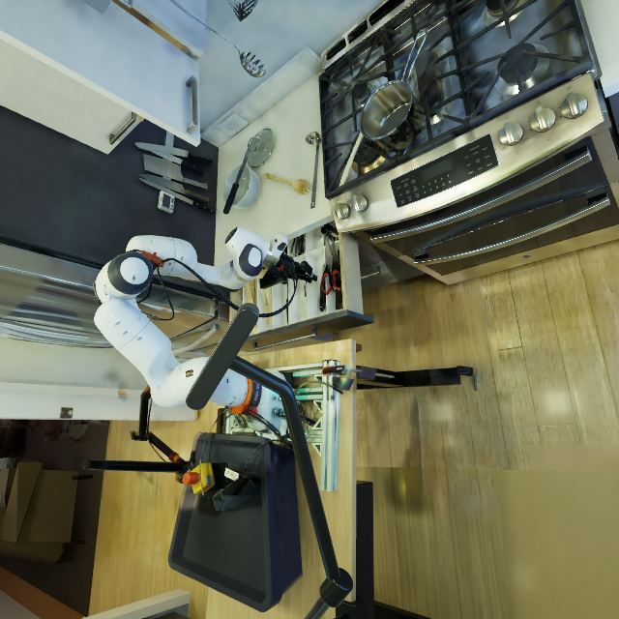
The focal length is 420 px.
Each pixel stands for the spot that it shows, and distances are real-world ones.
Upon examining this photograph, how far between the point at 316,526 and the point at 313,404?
69.2 centimetres

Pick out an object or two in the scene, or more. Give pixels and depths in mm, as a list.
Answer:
- cast iron stove grates (373, 39): 1413 mm
- open drawer (340, 317): 1391 mm
- range knob (506, 136): 1045 mm
- steel pot (402, 123): 1133 mm
- oven (462, 252): 1562 mm

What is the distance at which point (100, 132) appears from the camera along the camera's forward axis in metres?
1.46

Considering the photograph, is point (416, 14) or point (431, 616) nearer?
point (416, 14)

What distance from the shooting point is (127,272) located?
102.4 cm

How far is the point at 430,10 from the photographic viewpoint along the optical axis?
1310mm

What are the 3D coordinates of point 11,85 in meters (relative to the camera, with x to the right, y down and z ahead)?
(-0.885, -0.664, 1.256)

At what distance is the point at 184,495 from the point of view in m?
1.35

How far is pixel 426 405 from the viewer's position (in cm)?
203.6

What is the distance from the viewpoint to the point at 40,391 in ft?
8.19

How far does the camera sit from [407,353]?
2.16 m

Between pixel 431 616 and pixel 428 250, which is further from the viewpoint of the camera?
pixel 431 616

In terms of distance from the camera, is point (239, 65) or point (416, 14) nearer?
point (416, 14)

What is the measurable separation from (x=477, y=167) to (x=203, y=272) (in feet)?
2.80

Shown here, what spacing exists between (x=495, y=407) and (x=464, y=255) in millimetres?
711

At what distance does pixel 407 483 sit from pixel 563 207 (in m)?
1.38

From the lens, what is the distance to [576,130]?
3.187 feet

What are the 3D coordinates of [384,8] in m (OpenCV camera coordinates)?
(0.246, -0.991, 1.392)
